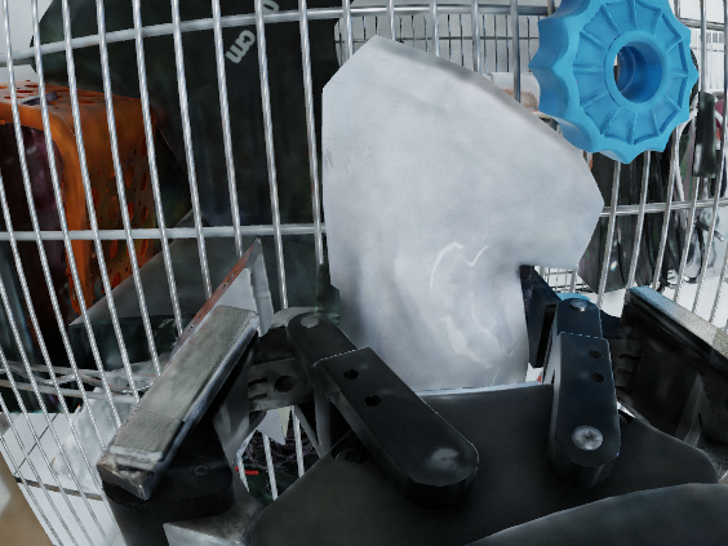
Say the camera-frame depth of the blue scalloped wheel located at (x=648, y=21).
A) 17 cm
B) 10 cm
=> A) 17 cm
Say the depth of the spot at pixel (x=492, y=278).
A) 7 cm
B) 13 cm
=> B) 13 cm
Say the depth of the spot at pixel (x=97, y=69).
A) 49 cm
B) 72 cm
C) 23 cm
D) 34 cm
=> A) 49 cm
